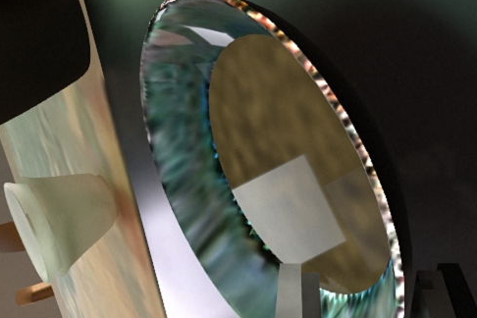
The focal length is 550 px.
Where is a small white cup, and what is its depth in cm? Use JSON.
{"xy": [39, 256], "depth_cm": 29.3}
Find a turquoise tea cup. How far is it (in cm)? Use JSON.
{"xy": [258, 162], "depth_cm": 12.9}
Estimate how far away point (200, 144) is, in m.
0.145
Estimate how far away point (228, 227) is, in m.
0.145
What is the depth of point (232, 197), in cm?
14.6
